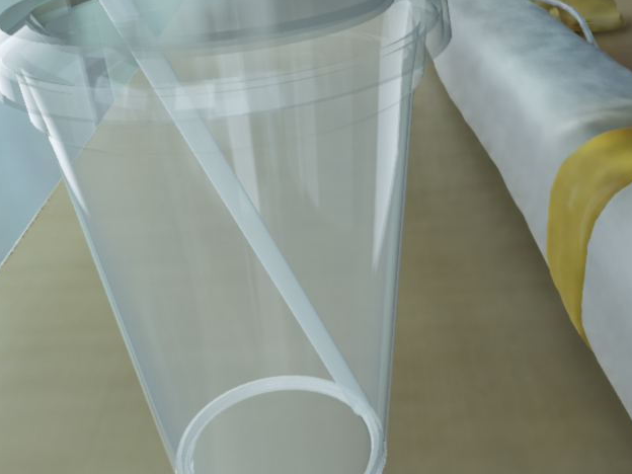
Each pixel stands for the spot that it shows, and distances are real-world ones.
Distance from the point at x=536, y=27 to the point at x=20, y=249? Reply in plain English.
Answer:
Measured in 3D, the distance from the point at x=20, y=249 to the point at x=536, y=27 is 26.1 cm.
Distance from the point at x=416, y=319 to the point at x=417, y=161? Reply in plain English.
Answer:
Measured in 3D, the distance from the point at x=417, y=161 to the point at x=416, y=319 is 14.1 cm.
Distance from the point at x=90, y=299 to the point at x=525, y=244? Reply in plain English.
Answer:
Measured in 3D, the distance from the point at x=525, y=244 to the point at x=90, y=299 is 17.9 cm.
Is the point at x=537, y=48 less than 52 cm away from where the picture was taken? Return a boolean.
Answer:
True
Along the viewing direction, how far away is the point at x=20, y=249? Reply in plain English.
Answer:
The point at x=20, y=249 is at a depth of 34.0 cm.
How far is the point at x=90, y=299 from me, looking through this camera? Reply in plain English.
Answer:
The point at x=90, y=299 appears at a camera distance of 29.8 cm.
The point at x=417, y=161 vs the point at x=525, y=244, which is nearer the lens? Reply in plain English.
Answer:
When the point at x=417, y=161 and the point at x=525, y=244 are compared by distance to the camera, the closer is the point at x=525, y=244.
